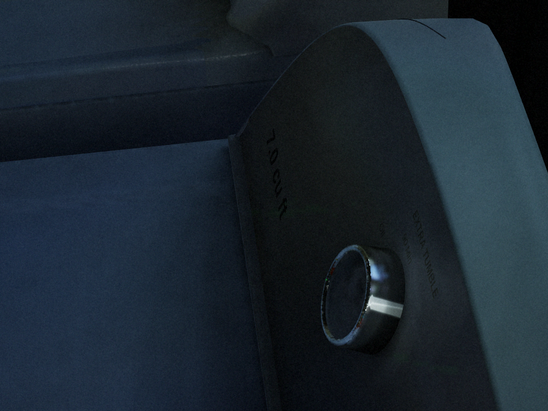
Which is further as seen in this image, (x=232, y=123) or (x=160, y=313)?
(x=232, y=123)

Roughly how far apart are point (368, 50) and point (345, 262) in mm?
124

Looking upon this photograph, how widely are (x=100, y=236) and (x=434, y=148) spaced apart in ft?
0.86

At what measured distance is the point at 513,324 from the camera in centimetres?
65.3

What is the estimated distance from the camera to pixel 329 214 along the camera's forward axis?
80.2 centimetres

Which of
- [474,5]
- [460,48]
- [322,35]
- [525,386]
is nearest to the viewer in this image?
[525,386]

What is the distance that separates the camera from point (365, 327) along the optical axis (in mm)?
711

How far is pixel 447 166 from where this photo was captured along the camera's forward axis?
71.4 cm

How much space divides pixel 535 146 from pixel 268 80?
1.034ft

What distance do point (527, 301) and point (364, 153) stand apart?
14.9cm

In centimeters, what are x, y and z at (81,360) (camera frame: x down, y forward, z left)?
(8.5, 85.2, 10.5)

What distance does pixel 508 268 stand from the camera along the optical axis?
67.3 cm

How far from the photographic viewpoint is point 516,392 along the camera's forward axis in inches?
24.80

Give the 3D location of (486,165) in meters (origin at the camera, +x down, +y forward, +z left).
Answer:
(-0.018, 0.716, -0.097)

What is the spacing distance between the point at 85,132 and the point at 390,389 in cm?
39.3

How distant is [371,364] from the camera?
731 millimetres

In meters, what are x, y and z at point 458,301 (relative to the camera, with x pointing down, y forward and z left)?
(0.041, 0.670, -0.079)

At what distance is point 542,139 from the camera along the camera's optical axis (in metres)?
1.62

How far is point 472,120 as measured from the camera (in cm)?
73.8

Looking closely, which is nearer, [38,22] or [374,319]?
[374,319]

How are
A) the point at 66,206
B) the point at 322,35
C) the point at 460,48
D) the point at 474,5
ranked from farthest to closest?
the point at 474,5 → the point at 66,206 → the point at 322,35 → the point at 460,48

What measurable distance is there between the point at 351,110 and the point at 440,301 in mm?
153
